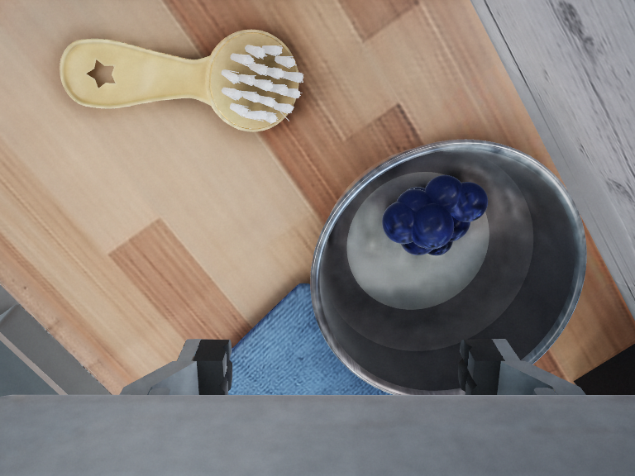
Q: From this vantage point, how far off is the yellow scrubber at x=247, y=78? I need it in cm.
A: 21.8cm
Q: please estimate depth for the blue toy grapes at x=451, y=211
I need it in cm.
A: 24.9cm
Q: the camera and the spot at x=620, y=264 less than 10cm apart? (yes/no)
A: no
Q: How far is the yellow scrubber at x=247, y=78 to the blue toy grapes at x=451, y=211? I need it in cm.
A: 10.3cm
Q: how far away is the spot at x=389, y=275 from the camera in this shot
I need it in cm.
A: 28.3cm
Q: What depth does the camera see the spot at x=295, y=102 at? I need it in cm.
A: 25.2cm
